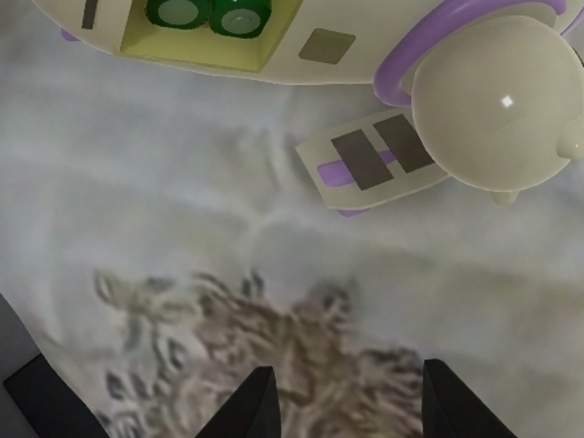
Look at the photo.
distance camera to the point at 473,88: 5 in.
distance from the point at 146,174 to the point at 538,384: 6 in.
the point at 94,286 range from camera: 8 in.
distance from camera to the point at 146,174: 8 in.
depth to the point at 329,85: 8 in.
